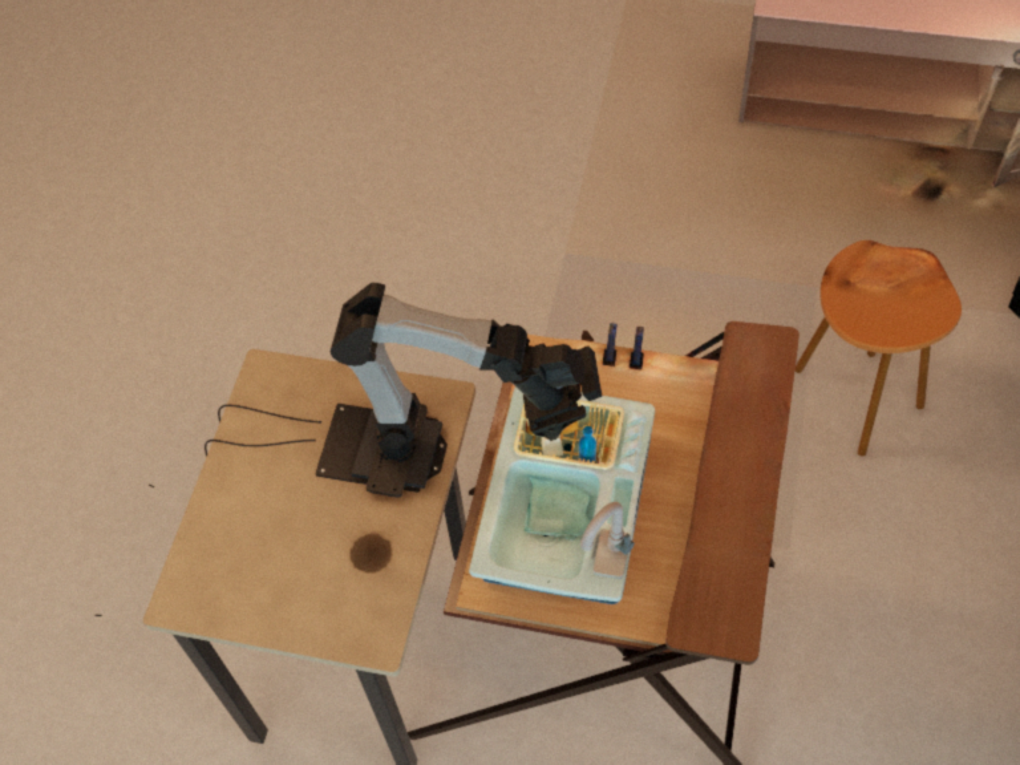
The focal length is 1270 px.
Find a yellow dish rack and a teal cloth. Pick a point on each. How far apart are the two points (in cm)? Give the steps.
Yellow dish rack: pixel (603, 464), depth ~ 223.5 cm
Teal cloth: pixel (551, 500), depth ~ 226.1 cm
Offset across the image ~ 11.2 cm
Depth offset = 226.1 - 223.5 = 2.6 cm
Distance = sqrt(offset across the image**2 + depth offset**2) = sqrt(11.2**2 + 2.6**2) = 11.5 cm
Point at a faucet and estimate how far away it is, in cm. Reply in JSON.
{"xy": [608, 558], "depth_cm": 213.2}
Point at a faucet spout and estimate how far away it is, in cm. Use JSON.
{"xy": [624, 541], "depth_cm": 208.9}
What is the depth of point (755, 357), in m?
2.332
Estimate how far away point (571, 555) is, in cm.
221.2
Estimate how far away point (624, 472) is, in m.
2.230
